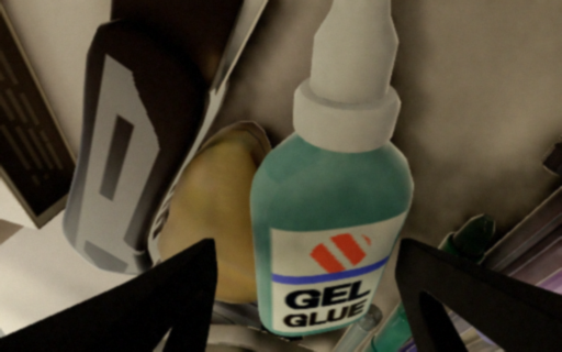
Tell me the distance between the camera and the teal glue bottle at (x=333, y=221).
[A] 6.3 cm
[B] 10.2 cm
A
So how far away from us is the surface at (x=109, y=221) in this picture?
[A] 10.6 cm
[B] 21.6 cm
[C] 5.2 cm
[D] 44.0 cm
A
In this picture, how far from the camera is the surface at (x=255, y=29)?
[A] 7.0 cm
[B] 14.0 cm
A
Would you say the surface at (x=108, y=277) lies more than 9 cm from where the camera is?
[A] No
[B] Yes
B
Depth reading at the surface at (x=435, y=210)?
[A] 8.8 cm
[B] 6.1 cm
A
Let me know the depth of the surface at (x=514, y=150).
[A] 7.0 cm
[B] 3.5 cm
A
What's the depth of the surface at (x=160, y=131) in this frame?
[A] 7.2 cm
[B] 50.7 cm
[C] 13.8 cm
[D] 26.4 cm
A
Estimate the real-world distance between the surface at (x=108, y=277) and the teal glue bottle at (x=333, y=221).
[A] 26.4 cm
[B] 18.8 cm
B
